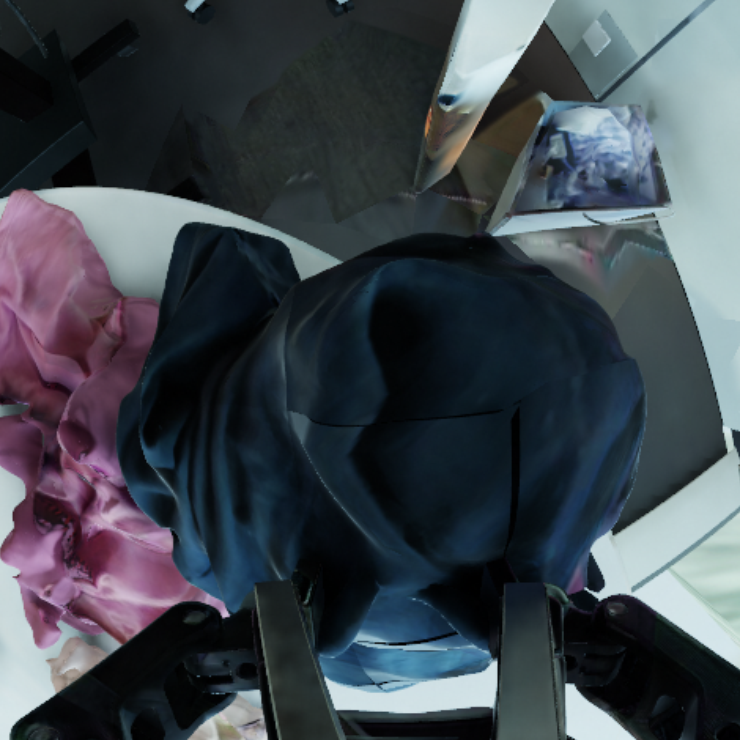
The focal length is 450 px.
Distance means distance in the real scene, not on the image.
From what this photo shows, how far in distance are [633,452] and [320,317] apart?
0.101 m

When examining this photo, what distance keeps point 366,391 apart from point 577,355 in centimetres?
5.0

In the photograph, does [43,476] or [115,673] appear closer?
[115,673]

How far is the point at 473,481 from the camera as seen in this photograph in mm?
95

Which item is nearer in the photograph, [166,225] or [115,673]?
[115,673]

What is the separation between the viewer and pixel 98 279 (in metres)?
0.239

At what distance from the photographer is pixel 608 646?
0.080 metres

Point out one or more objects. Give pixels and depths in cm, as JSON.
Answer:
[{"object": "upright tapered box", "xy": [479, 38], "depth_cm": 43.9}, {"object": "dark blue cloth", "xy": [436, 405], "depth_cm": 9.4}]

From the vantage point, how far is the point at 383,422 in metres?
0.095

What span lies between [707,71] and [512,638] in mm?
1004

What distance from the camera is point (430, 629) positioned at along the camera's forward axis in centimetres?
12.3

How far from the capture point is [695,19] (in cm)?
50.1

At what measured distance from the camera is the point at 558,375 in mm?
96

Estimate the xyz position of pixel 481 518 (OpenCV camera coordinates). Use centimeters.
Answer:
(2.5, 3.4, 9.8)

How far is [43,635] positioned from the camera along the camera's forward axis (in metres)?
0.196

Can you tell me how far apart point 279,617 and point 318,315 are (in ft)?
0.221

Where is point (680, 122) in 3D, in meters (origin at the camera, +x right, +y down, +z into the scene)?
(0.670, -0.534, 0.708)

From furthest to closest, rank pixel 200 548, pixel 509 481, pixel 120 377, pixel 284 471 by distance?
1. pixel 120 377
2. pixel 200 548
3. pixel 284 471
4. pixel 509 481
